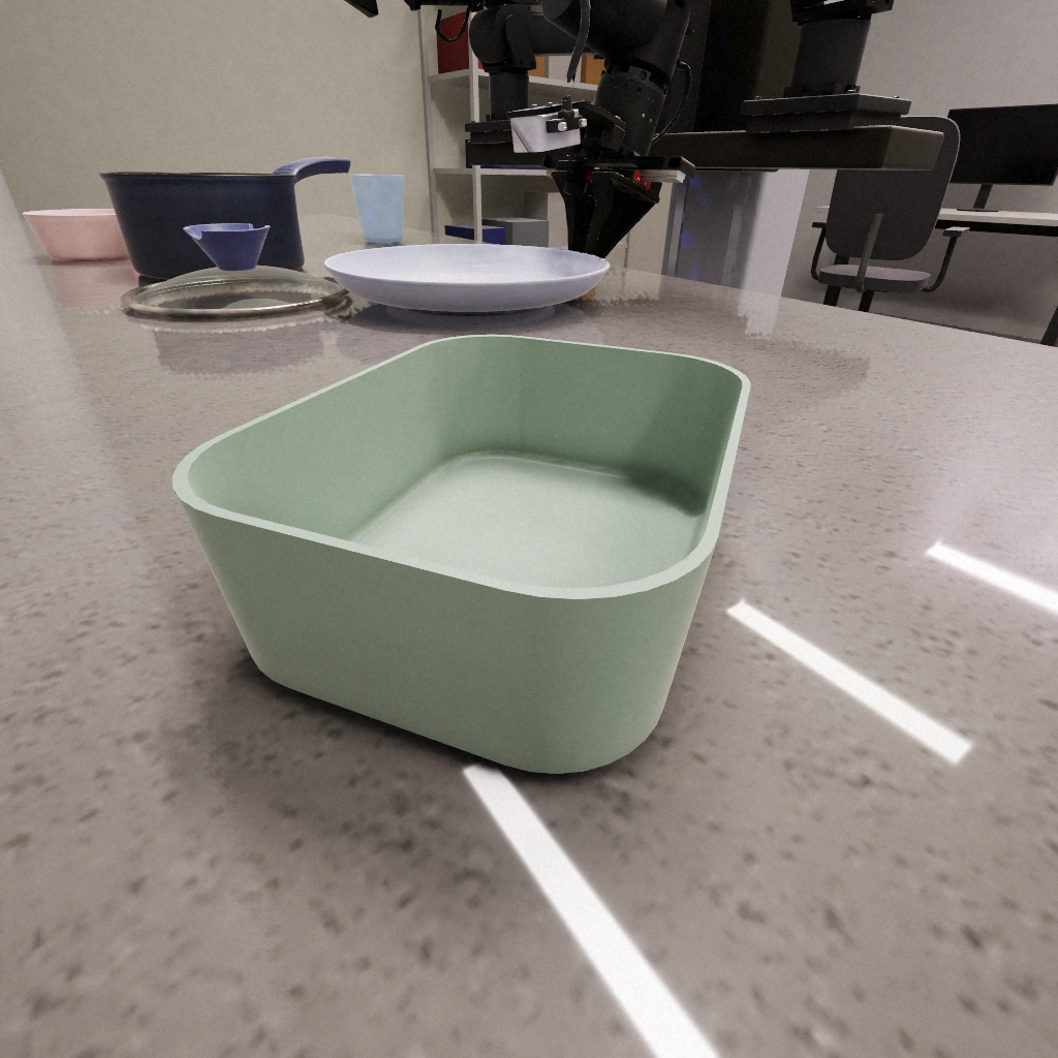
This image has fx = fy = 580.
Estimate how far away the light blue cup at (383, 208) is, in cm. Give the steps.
Actual size ~ 6.6 cm
Edges: (356, 208), (403, 208)
Size in pixels = 403 - 356 = 47 px
Depth = focal length * actual size / size in pixels = 580 * 6.6 / 47 = 81.4 cm
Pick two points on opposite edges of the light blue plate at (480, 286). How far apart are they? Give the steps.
Actual size ~ 19.1 cm
Edges: (334, 279), (601, 279)
Size in pixels = 601 - 334 = 267 px
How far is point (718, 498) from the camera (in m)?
0.10
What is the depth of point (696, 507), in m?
0.18
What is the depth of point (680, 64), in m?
0.49
